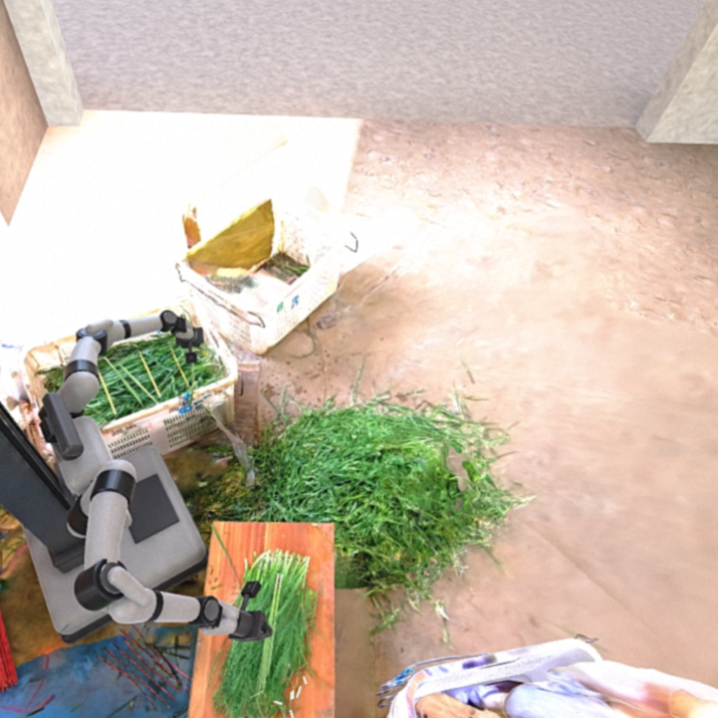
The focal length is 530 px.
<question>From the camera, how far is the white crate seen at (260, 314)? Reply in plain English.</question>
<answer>It's roughly 216 cm from the lens.</answer>
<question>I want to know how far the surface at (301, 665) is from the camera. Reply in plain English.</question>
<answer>Roughly 148 cm from the viewpoint.</answer>
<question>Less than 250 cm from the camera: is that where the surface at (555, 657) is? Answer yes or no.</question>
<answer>Yes</answer>
